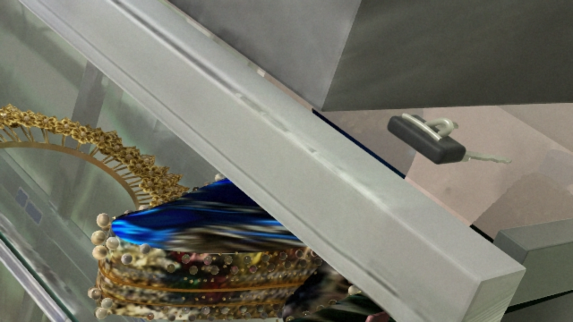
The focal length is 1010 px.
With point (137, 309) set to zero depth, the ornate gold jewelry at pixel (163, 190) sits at 21.4 centimeters.
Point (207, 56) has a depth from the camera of 69.6 centimeters.
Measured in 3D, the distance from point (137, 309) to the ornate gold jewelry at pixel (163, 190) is 23.3 centimeters.
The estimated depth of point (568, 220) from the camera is 63.5 centimeters.
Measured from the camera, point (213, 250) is 83.6 centimeters away.
